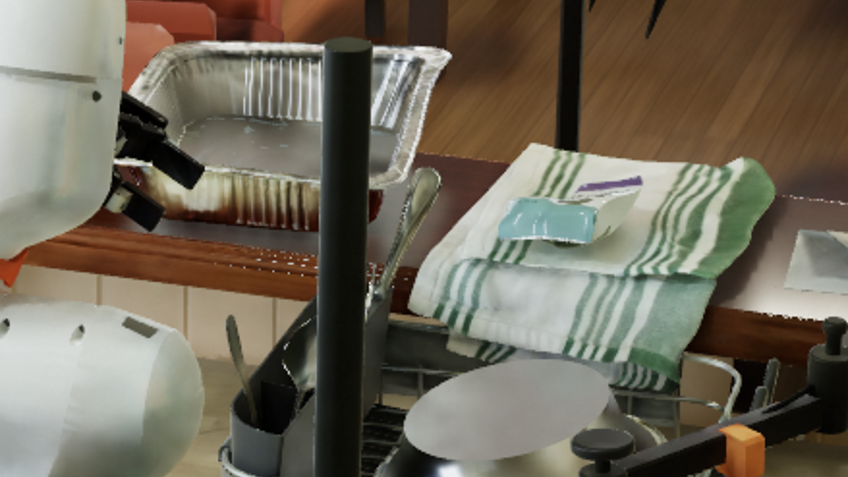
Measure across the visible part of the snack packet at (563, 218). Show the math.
Physical size ≈ 11.5 cm
Edges: (498, 232), (633, 204)
Size in pixels = √((633 - 498)² + (232 - 204)²) = 138 px
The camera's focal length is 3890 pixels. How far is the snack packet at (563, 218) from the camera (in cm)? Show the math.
Distance = focal length · physical size / size in pixels = 3890 · 11.5 / 138 = 324.2 cm
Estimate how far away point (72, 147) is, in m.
2.345
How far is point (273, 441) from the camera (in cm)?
288.1
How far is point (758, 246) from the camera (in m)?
3.238
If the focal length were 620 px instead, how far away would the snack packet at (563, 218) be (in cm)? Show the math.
Distance = focal length · physical size / size in pixels = 620 · 11.5 / 138 = 51.7 cm
